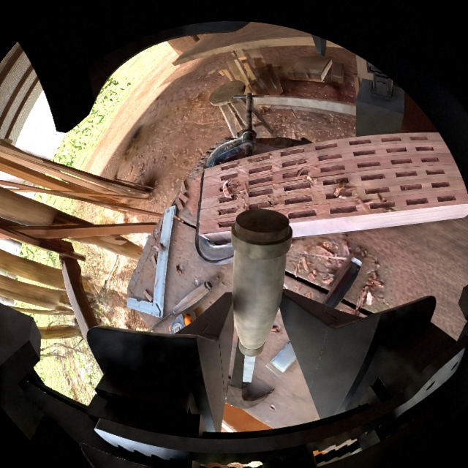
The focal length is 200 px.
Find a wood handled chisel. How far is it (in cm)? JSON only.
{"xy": [259, 276], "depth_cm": 8.1}
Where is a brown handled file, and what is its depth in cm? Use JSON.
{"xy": [191, 295], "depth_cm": 41.4}
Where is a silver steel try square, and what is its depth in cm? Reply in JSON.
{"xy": [159, 294], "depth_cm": 47.5}
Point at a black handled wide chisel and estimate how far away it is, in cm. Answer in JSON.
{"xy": [344, 281], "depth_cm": 28.9}
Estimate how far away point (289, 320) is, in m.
0.09
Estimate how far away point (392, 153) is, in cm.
25.1
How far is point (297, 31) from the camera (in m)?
0.69
